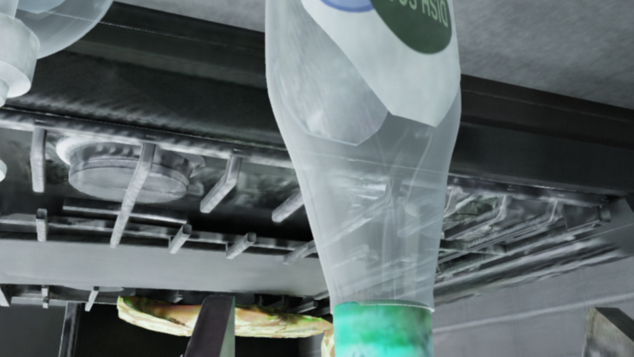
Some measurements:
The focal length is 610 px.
left or right from the gripper to the clear dish soap bottle seen at (336,110): left
planar gripper move to point (247,96) (centimetres): 5.8 left; 3.3 up
point (205,80) fingertip range (centimetres): 26.3
